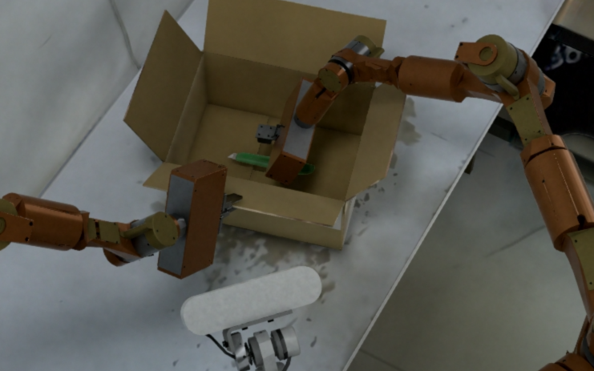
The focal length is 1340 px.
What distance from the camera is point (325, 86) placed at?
205.8cm

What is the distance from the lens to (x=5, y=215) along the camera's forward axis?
1445mm

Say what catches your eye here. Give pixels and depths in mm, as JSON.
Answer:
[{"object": "green cutter", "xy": [254, 159], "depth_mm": 2290}]

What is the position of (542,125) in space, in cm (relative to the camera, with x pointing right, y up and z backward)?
(31.6, 7.7, -173.1)

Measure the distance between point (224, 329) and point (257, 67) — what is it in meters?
0.866

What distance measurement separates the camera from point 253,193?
6.820ft

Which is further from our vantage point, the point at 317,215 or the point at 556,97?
the point at 556,97

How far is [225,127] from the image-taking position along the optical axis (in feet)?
7.766

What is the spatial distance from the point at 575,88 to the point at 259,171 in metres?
1.001

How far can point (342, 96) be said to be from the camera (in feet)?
7.468

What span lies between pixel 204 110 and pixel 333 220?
461 mm

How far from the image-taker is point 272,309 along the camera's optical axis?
1460 mm

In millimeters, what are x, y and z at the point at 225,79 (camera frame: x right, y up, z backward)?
(-123, 183, -2320)

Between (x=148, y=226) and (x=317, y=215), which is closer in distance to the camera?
(x=148, y=226)

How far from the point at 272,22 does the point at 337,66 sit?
0.227m

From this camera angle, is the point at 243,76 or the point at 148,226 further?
the point at 243,76

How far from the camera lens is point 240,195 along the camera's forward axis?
2064mm

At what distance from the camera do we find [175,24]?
2205 millimetres
